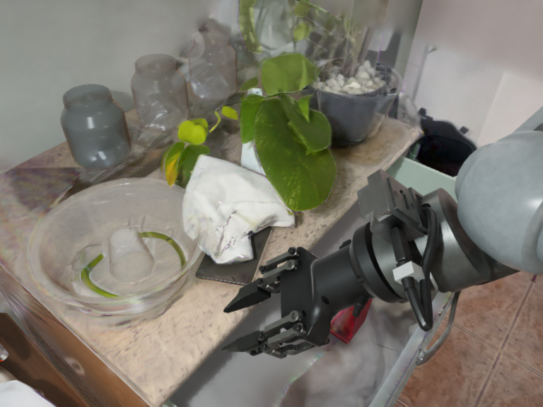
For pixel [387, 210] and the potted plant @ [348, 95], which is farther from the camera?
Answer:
the potted plant @ [348, 95]
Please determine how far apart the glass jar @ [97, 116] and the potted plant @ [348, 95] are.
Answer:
42.7 centimetres
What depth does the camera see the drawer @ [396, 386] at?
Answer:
52.4 centimetres
